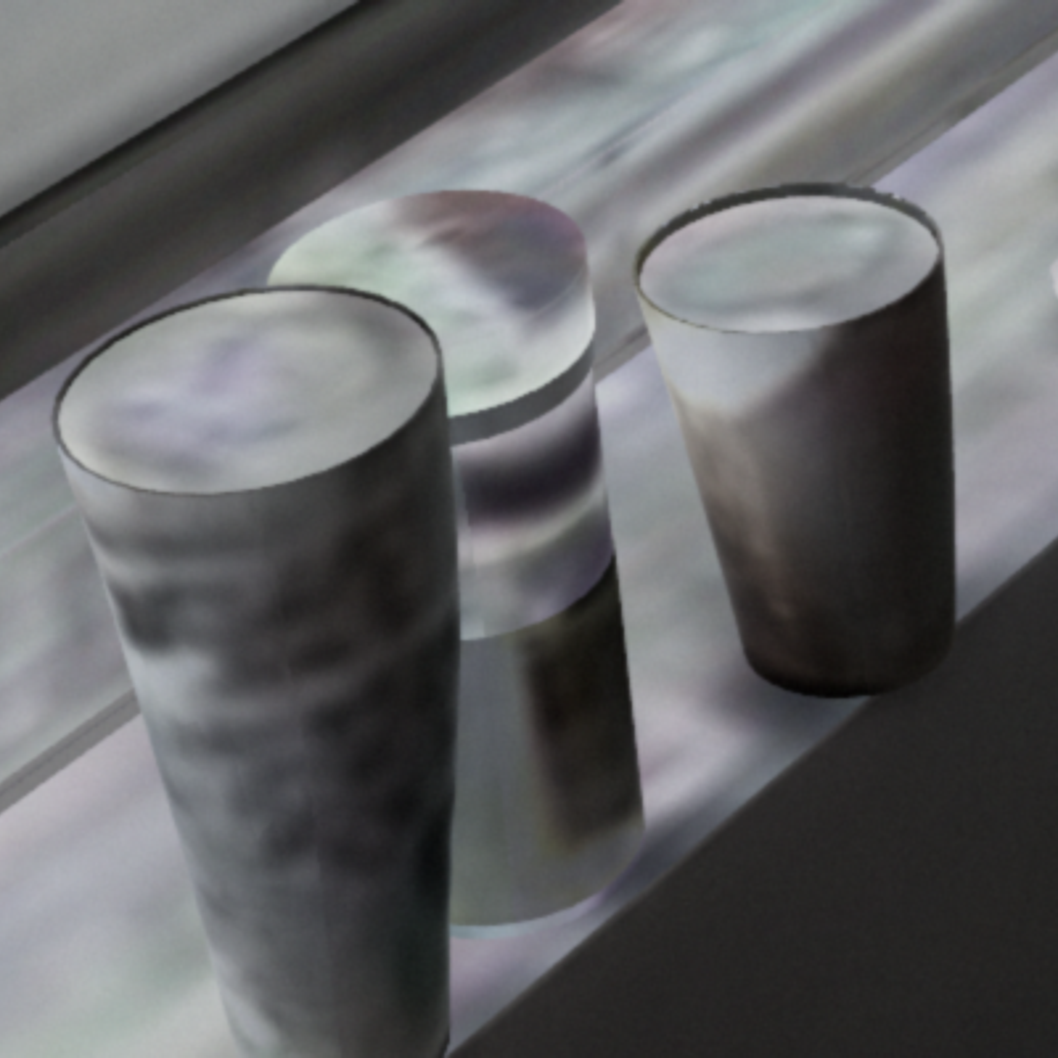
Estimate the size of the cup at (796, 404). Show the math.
Actual size ≈ 11.9 cm
Edges: (783, 182), (814, 695)
Apparent size = √((814 − 783)² + (695 − 182)²) = 514 px
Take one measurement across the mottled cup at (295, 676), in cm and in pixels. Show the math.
Actual size ≈ 6.2 cm
Edges: (135, 691), (460, 661)
Apparent size = √((460 − 135)² + (691 − 661)²) = 326 px
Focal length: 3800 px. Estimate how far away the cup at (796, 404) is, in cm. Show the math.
Depth = focal length × actual size / apparent size = 3800 × 11.9 / 514 = 88.0 cm
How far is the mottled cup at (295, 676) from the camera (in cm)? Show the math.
Depth = focal length × actual size / apparent size = 3800 × 6.2 / 326 = 72.3 cm
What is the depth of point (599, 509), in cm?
79.6
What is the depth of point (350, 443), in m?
0.683
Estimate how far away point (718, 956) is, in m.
0.862
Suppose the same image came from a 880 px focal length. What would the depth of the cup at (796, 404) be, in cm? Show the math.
Depth = focal length × actual size / apparent size = 880 × 11.9 / 514 = 20.4 cm
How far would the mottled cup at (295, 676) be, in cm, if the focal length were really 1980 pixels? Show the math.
Depth = focal length × actual size / apparent size = 1980 × 6.2 / 326 = 37.7 cm
